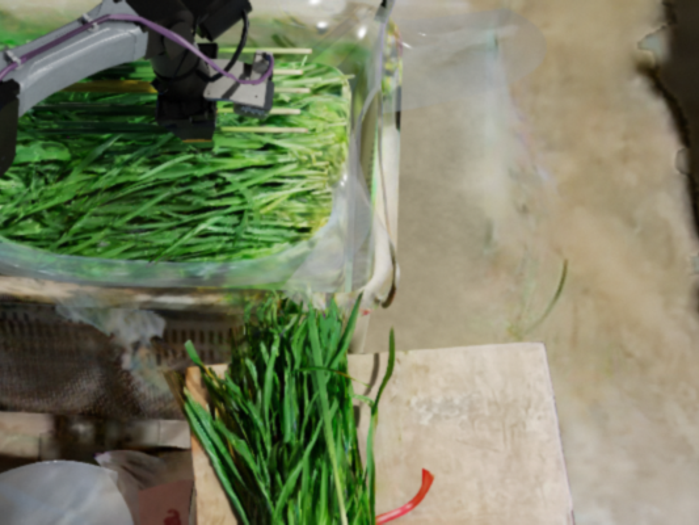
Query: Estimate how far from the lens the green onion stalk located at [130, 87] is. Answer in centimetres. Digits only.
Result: 350
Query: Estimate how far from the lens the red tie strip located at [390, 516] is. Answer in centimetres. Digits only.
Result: 331
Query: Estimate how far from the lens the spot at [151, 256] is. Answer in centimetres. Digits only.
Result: 349
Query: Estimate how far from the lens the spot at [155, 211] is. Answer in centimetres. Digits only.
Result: 348
